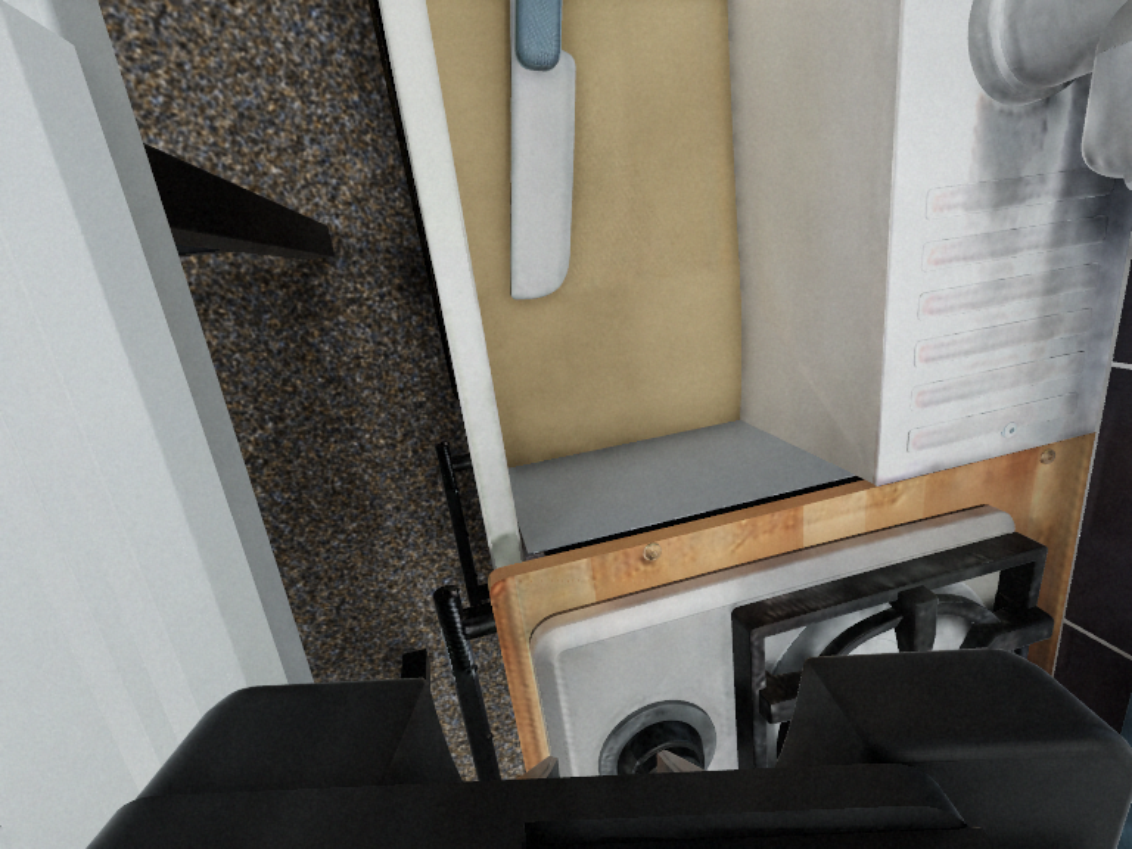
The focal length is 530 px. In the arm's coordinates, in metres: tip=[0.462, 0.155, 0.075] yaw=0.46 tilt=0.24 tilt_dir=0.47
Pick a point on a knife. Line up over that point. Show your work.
Knife: pixel (538, 230)
Where the gripper would land: (565, 646)
Gap right in the image ≈ 0.022 m (measured parallel to the ground, though from here the point appears left of the landing spot)
Gap up in the image ≈ 0.145 m
Image right, in the arm's axes = (cos(yaw), sin(yaw)) = (cos(0.46), sin(0.46)) = (0.896, 0.444)
Image up, in the arm's axes = (-sin(yaw), cos(yaw)) = (-0.444, 0.896)
Move = gap right × image right + gap up × image up = 0.022 × (0.896, 0.444) + 0.145 × (-0.444, 0.896) = (-0.045, 0.140) m
Goal = tip + move = (0.462, 0.155) + (-0.045, 0.140) = (0.417, 0.295) m
Length of the move = √((-0.045)² + 0.140²) = 0.147 m
Lined up already (within 0.02 m)? 0.147 ≥ 0.02, so no
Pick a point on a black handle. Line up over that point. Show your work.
Black handle: pixel (465, 668)
Where the gripper would land: (565, 646)
Gap right in the image ≈ -0.041 m
Gap up in the image ≈ -0.080 m
Image right, in the arm's axes = (cos(yaw), sin(yaw)) = (cos(0.46), sin(0.46)) = (0.896, 0.444)
Image up, in the arm's axes = (-sin(yaw), cos(yaw)) = (-0.444, 0.896)
Move = gap right × image right + gap up × image up = -0.041 × (0.896, 0.444) + (-0.080) × (-0.444, 0.896) = (-0.001, -0.090) m
Goal = tip + move = (0.462, 0.155) + (-0.001, -0.090) = (0.461, 0.065) m
Length of the move = √((-0.001)² + (-0.090)²) = 0.090 m
Lined up already (within 0.02 m)? 0.090 ≥ 0.02, so no
